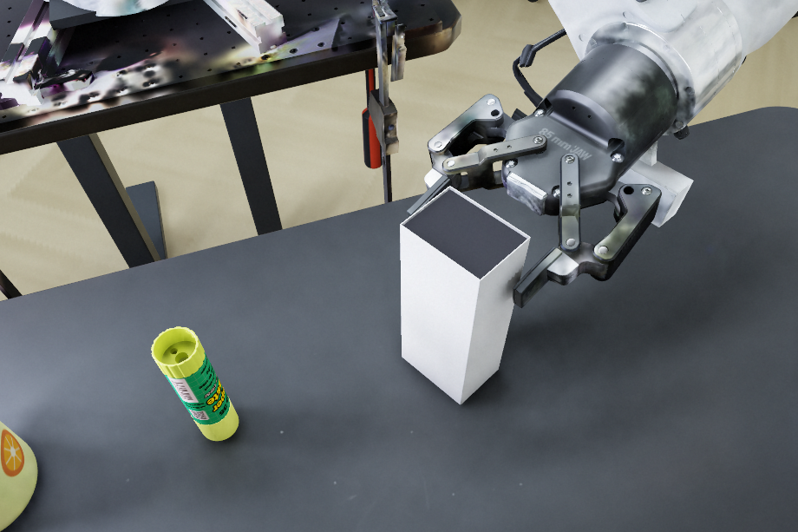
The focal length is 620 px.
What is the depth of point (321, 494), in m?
0.45
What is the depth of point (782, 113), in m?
0.63
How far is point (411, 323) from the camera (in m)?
0.46
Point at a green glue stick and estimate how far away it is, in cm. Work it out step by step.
Location: (192, 370)
Edges: (172, 387), (211, 364)
Apparent span = sqrt((211 - 172)^2 + (387 - 364)^2) = 45 px
True span ≈ 2.9 cm
Depth = focal length * true span / apparent span = 620 * 2.9 / 45 = 40.0 cm
